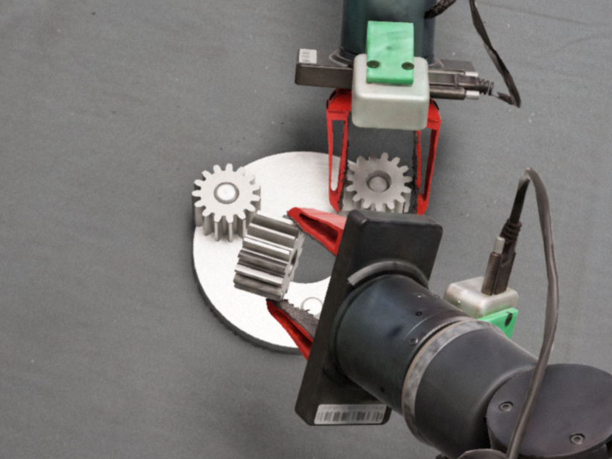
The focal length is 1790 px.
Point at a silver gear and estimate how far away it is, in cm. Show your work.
Position in the image: (246, 203)
Edge pixels: (224, 170), (228, 242)
Size in the image = sqrt((228 - 224)^2 + (242 - 170)^2) = 72 px
True size ≈ 4.4 cm
Depth = focal length * true size / size in the image = 1790 * 4.4 / 72 = 109.4 cm
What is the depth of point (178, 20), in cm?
118.8
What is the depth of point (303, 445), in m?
1.051
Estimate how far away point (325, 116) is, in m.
1.160
